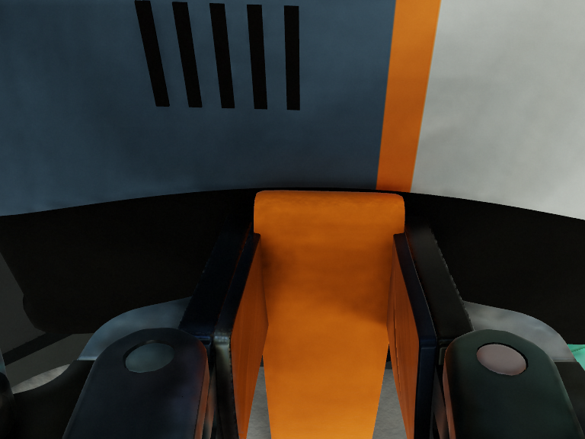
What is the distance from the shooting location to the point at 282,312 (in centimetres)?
10.3

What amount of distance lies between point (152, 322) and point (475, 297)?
72mm

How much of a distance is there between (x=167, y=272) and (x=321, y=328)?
35 mm

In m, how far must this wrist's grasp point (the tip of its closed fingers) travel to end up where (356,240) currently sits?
0.01

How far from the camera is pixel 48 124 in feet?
0.30

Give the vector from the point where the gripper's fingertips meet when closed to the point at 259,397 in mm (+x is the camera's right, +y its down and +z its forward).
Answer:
(-18, 52, 86)

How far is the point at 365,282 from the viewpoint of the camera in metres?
0.10

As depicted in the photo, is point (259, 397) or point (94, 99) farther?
point (259, 397)

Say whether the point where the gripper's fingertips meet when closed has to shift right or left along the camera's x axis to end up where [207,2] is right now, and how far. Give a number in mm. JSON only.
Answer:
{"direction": "left", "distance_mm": 18}

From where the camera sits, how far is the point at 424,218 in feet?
0.32

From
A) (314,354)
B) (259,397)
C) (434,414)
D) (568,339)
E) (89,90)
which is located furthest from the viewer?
(259,397)

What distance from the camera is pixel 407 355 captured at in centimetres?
7.6

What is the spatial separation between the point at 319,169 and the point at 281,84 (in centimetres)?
1.7

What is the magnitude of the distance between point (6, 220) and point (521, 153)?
0.10 m

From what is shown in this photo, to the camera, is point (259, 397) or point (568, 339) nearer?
point (568, 339)

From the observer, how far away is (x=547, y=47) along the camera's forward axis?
77mm

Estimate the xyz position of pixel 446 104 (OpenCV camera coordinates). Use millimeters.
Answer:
(24, -18, 84)

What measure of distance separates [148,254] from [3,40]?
4.7 centimetres

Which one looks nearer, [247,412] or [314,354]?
[247,412]

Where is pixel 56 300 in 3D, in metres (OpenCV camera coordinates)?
(-0.055, 0.019, 0.134)

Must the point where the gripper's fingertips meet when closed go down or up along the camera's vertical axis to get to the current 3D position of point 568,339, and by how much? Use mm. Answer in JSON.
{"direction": "down", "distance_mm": 21}

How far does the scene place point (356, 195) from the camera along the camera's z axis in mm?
93

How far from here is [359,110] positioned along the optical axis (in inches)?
3.37

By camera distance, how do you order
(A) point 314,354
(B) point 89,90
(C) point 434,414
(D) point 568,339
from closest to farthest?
(C) point 434,414, (B) point 89,90, (A) point 314,354, (D) point 568,339

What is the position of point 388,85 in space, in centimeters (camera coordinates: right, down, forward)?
(1.4, -2.0, 8.2)

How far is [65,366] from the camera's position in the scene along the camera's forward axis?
0.19 metres

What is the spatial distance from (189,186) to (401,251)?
3.8 cm
